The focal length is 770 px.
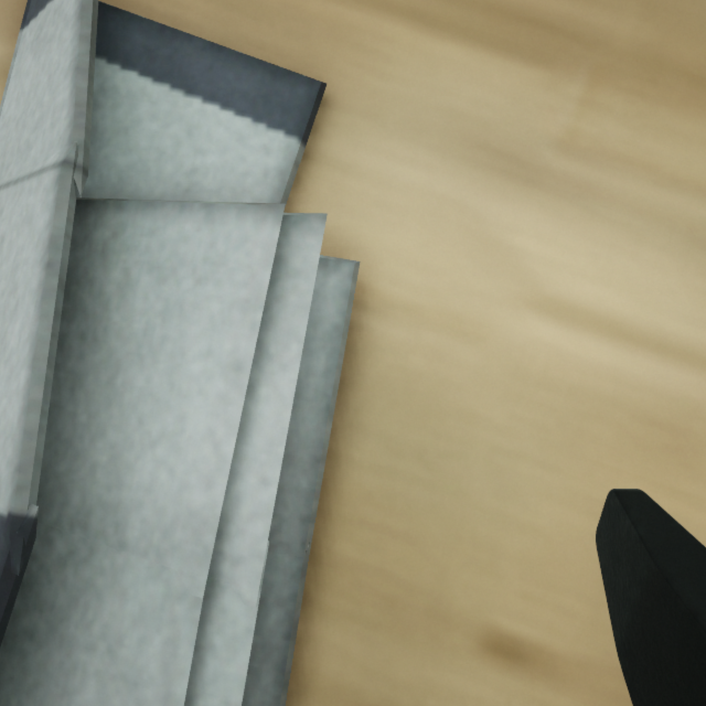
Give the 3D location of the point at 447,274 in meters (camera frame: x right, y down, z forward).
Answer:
(0.024, -0.020, 0.200)

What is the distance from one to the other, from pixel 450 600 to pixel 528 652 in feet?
0.074

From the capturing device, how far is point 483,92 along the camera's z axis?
209 millimetres

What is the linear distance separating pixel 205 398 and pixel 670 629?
0.314 feet

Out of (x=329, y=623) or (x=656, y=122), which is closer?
(x=329, y=623)

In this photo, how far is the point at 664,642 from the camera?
0.267ft

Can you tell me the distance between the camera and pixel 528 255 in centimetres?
20.2

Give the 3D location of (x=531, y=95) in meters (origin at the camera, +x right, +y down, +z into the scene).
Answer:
(0.048, -0.069, 0.209)

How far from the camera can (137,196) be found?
0.641ft

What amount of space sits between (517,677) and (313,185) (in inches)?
5.28

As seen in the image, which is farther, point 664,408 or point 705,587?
point 664,408

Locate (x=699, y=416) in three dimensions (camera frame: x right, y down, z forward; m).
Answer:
(0.088, 0.016, 0.197)

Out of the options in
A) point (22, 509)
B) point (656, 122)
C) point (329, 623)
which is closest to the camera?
point (22, 509)

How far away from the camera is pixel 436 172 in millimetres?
205

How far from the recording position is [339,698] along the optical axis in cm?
18.3

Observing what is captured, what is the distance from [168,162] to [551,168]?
0.329ft

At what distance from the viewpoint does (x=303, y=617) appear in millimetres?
186

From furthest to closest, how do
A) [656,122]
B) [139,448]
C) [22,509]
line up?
1. [656,122]
2. [139,448]
3. [22,509]

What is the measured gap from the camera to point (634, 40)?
0.212 m

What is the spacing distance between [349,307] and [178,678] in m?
0.090

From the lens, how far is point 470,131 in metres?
0.207

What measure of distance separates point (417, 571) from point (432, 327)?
6.2 centimetres
